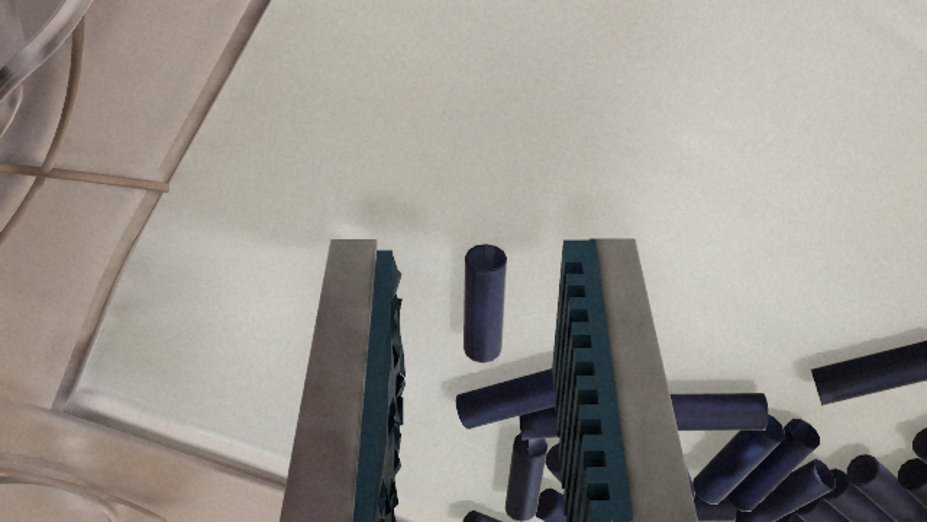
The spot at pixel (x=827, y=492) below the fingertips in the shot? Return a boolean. True
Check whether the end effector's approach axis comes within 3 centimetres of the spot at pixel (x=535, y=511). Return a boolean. False
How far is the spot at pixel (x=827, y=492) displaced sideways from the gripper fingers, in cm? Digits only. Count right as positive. +6.3
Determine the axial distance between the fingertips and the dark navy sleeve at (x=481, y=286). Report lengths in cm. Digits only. 1.4
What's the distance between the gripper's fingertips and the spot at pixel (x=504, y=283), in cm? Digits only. 2.0
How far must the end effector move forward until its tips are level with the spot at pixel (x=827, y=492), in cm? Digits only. 1.4
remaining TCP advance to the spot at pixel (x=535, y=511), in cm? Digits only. 1.5
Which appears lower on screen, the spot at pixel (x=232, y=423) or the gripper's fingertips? The spot at pixel (x=232, y=423)
